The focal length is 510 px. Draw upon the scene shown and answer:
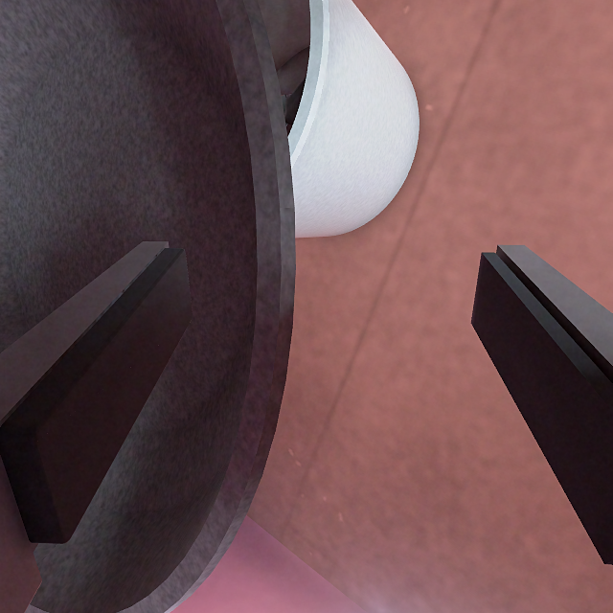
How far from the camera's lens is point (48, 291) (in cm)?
28.4

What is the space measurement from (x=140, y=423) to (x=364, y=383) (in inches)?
9.72

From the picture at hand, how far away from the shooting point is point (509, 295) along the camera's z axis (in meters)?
0.065

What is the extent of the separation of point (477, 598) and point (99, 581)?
33.7cm

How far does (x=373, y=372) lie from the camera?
45.1 cm

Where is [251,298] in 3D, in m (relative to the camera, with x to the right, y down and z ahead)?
(-0.021, -0.003, 0.197)

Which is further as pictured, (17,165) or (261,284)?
(17,165)

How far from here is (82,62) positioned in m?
0.242

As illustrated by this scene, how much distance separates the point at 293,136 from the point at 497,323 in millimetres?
209

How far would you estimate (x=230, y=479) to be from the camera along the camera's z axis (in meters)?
0.131

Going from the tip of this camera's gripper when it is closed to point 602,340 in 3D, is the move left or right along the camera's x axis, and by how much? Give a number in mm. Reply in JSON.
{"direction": "right", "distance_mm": 26}

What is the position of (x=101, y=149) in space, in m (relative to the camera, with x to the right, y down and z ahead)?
(-0.098, -0.075, 0.242)

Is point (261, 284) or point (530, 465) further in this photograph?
point (530, 465)

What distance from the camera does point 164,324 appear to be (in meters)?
0.069

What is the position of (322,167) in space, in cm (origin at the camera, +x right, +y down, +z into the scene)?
(0.9, -8.2, 29.8)

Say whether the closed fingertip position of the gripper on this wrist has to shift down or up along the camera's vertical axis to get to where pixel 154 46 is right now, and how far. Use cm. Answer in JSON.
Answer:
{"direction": "up", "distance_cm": 10.6}

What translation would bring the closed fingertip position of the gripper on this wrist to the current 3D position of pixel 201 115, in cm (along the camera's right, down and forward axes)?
(-4.6, -7.3, 12.1)

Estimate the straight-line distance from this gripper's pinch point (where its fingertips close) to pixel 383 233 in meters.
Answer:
0.367

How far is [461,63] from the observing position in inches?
15.51

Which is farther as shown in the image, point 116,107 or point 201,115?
point 116,107

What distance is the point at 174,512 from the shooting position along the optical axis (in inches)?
7.95

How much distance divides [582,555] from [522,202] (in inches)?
10.39

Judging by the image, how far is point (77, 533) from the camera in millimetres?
234

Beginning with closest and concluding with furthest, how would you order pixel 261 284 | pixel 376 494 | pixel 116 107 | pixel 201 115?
pixel 261 284
pixel 201 115
pixel 116 107
pixel 376 494

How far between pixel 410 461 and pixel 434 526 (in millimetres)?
57

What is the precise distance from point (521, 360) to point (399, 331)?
37.9cm

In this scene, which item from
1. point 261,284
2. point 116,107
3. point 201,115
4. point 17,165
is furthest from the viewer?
point 17,165
